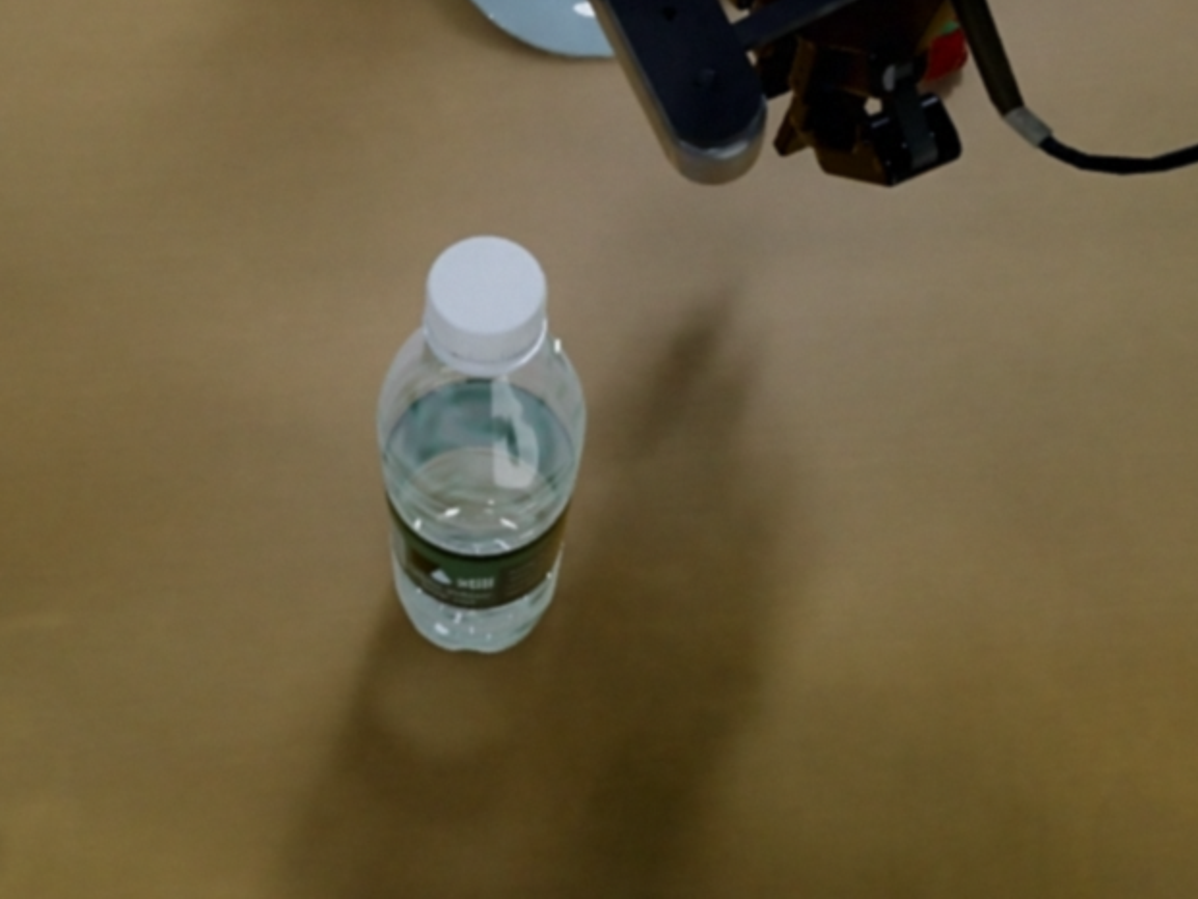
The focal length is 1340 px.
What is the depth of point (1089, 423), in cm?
57.4
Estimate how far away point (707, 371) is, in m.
0.58
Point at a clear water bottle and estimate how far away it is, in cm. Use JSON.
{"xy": [469, 550], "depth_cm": 41.4}
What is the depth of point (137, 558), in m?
0.54
